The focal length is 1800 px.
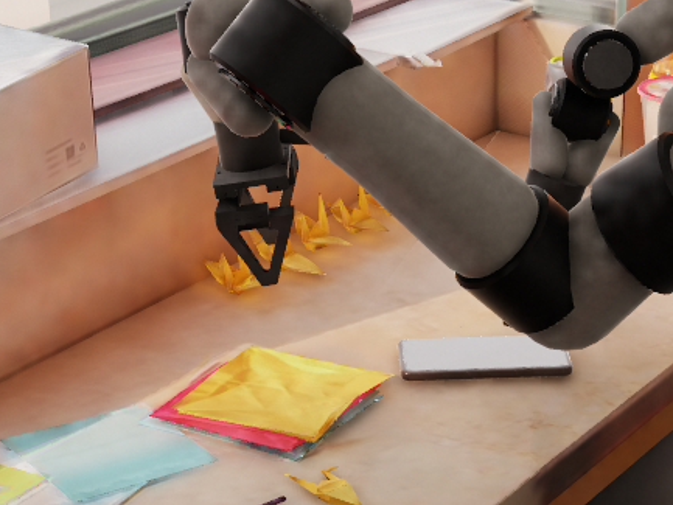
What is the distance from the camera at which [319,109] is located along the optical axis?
1177mm

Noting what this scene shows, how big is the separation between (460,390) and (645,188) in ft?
2.03

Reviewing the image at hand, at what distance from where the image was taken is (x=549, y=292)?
122.9cm

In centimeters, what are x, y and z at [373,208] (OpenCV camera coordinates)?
(4.6, -5.4, 222.1)

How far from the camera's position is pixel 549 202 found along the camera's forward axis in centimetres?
123.3

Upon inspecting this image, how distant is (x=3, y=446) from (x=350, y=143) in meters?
0.65

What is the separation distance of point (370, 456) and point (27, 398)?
0.36 metres

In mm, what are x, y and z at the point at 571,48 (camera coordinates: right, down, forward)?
(217, -188, 1661)

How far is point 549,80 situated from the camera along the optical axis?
7.063 ft

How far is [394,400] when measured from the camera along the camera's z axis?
1.75 metres

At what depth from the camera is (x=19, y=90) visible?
171.9cm

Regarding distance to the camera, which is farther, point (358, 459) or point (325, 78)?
point (358, 459)

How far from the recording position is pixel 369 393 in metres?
1.75

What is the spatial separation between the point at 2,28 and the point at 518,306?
31.73 inches

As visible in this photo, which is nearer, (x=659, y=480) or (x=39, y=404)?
(x=39, y=404)

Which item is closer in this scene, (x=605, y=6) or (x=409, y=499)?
(x=409, y=499)

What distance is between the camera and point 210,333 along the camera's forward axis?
1.90 meters
